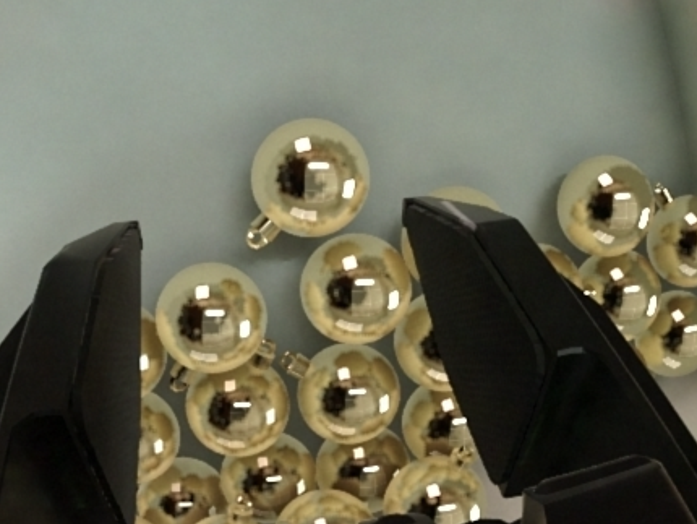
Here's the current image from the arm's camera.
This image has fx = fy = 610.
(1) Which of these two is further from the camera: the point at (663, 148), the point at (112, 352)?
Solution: the point at (663, 148)
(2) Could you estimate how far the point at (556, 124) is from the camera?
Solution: 18.3 cm
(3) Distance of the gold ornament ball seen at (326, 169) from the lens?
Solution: 14.5 cm
